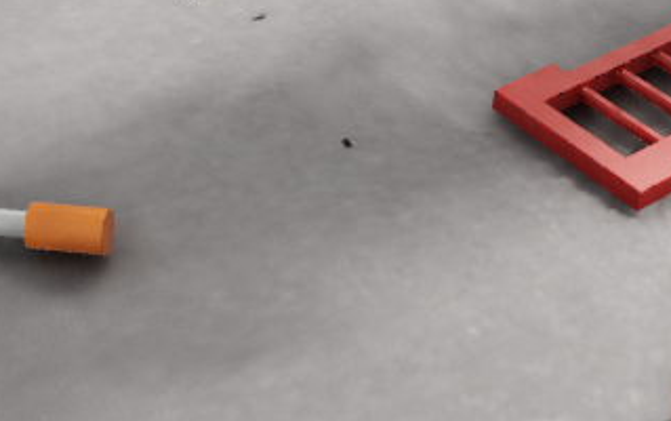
Prompt: Find the distance between the ladder at 646,175 and the camera. Use meters.
Response: ~0.396 m.

Prompt: Compute the depth of the surface at 310,121 in camera coordinates. Use meters.
Response: ~0.422 m.

Prompt: Give me the range from the camera to the surface at 402,255. Use meters.
Response: ~0.379 m.

Prompt: In this image, which is closer: the surface at 655,3 or the surface at 5,293?
Response: The surface at 5,293.

